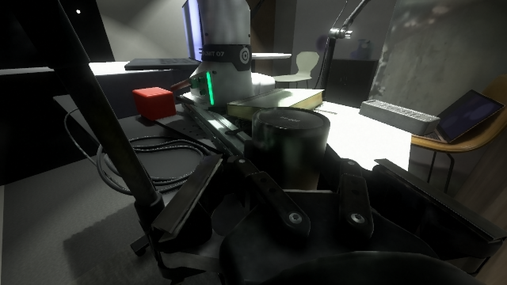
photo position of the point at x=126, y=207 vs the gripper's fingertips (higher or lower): Lower.
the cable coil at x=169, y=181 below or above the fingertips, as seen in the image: Below.
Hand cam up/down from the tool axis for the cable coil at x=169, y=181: Down.
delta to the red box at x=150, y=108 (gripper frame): Left: 292 mm, down: 36 mm, forward: 305 mm.
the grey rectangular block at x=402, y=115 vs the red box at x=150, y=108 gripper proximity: The grey rectangular block.
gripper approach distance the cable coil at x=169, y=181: 65 mm.
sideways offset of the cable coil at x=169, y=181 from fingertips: Left: 151 mm.
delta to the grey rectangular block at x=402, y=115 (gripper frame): Right: 251 mm, down: 17 mm, forward: 176 mm.
